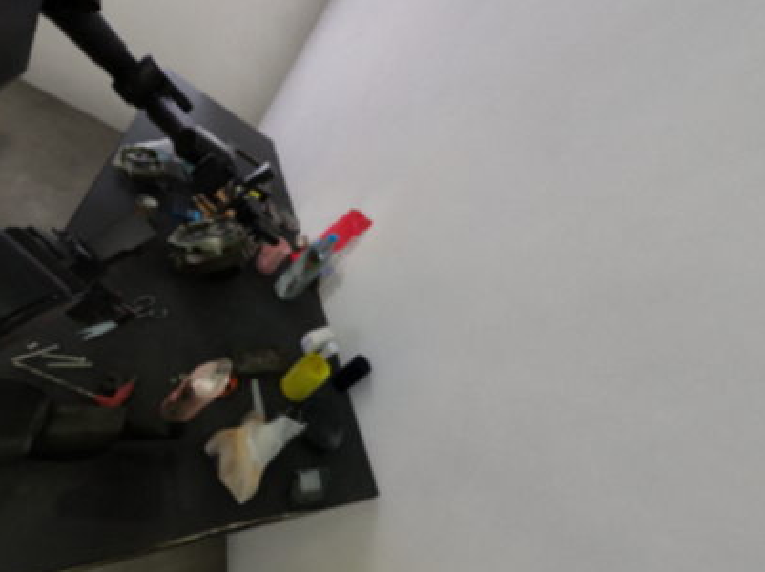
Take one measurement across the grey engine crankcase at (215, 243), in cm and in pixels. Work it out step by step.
Physical span ≈ 18.2 cm
Edges: (212, 219), (221, 283)
Span in pixels = √((221 - 212)² + (283 - 219)²) = 65 px
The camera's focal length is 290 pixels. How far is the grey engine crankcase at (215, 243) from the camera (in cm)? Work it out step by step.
Depth = focal length × physical span / span in pixels = 290 × 18.2 / 65 = 81.2 cm
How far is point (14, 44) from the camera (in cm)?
39.4
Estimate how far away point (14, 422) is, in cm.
36.1
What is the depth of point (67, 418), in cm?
41.3
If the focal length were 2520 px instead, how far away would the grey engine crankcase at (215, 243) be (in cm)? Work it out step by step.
Depth = focal length × physical span / span in pixels = 2520 × 18.2 / 65 = 705.6 cm
